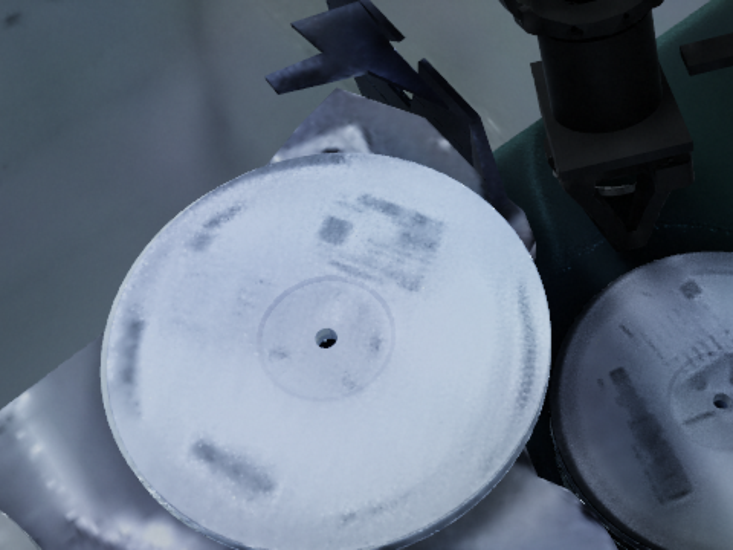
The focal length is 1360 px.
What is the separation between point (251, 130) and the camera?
173.0cm

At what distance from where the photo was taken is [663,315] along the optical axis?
72.3 centimetres

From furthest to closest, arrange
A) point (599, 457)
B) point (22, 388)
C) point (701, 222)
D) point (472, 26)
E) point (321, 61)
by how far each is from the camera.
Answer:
point (472, 26), point (22, 388), point (701, 222), point (599, 457), point (321, 61)

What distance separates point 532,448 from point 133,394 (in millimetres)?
260

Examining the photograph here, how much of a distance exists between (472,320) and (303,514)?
101 millimetres

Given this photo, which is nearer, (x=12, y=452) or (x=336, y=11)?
(x=12, y=452)

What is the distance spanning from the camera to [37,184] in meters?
1.73

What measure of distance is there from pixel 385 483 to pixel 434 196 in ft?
0.42

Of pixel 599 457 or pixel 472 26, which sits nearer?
pixel 599 457

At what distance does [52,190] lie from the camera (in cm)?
172.2

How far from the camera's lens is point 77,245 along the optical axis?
167.7cm

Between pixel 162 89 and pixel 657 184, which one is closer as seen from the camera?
pixel 657 184

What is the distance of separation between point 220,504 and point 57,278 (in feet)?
3.91

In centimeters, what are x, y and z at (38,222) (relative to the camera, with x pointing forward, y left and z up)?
(170.0, 40.7, 6.5)

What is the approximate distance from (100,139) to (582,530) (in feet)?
4.38

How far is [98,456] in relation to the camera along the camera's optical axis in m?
0.55

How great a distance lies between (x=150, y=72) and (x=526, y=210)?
109.5cm

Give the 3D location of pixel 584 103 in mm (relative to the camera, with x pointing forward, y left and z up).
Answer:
(665, -107, 84)

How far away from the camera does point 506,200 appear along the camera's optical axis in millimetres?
589

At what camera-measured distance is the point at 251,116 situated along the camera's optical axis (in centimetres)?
174.0

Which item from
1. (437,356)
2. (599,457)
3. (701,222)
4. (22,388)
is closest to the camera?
(437,356)

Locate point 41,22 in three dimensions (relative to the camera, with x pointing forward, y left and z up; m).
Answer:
(1.861, 0.441, 0.343)

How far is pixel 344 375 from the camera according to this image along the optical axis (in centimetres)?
53.2
